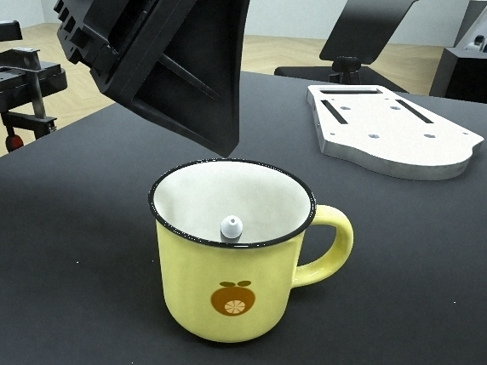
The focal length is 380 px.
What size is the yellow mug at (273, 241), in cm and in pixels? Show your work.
Actual span ≈ 11.7 cm
Opposite edges: (160, 261), (352, 228)
Span in the image = sqrt((352 - 160)^2 + (261 - 228)^2) = 195 px
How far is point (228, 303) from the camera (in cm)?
21.4
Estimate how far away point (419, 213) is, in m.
0.36
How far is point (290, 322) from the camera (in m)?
0.26
